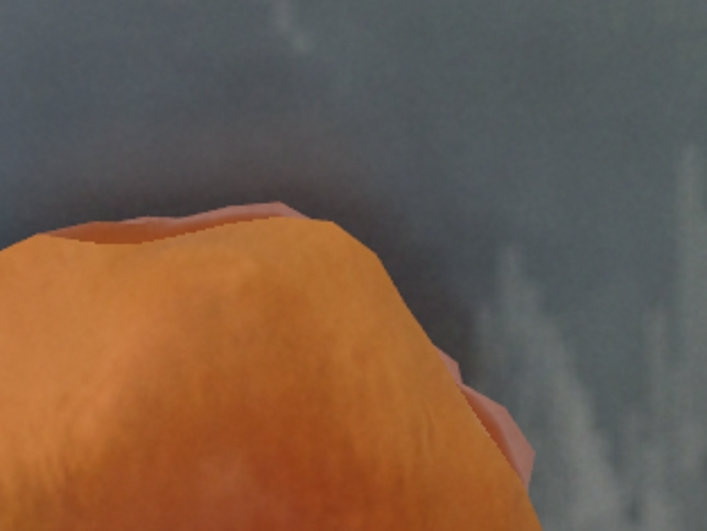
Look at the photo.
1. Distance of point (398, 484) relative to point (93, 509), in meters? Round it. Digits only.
0.03
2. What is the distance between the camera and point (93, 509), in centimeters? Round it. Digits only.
9
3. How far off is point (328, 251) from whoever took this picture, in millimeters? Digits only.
96
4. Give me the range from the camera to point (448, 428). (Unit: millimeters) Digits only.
101
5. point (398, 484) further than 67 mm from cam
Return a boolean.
True
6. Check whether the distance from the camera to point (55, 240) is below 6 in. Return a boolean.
True
